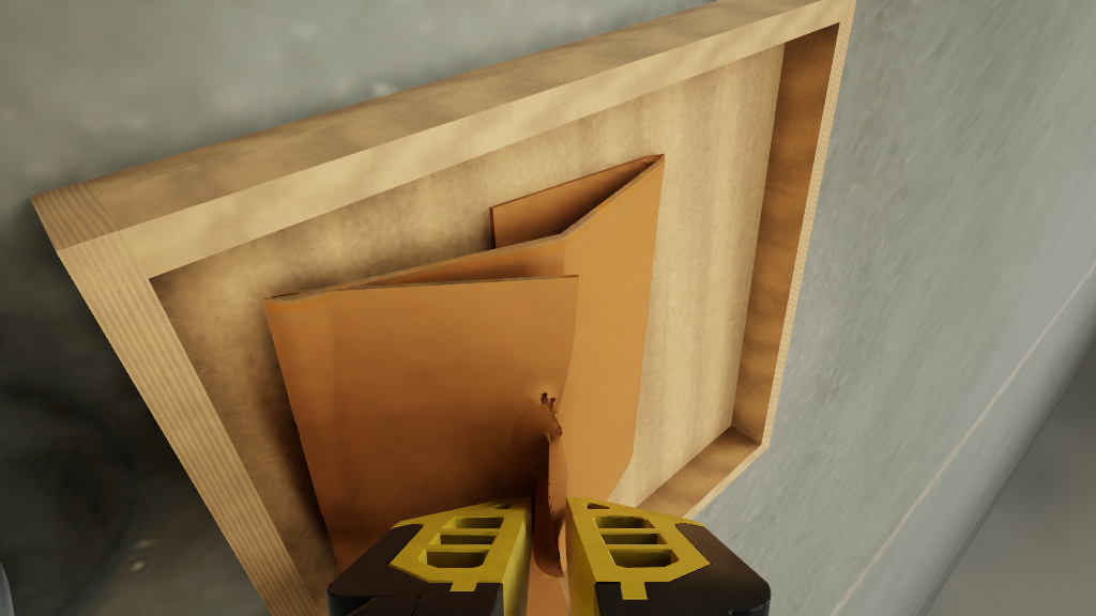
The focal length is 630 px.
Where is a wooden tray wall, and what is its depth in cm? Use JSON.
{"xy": [826, 56], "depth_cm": 19.8}
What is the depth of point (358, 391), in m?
0.13
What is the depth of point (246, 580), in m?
0.16
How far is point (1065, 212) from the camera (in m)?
0.77
